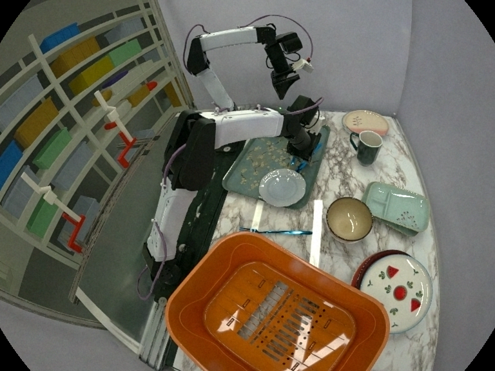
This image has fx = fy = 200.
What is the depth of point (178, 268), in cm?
49.7
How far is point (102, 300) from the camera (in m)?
0.493
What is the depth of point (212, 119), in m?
0.307
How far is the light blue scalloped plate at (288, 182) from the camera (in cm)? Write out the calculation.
Actual size ≈ 14.7 cm
Edges: (259, 187), (305, 187)
Size in pixels = 305 − 259 = 46 px
Depth = focal length × actual size ÷ size in pixels = 200 × 14.7 ÷ 46 = 63.9 cm
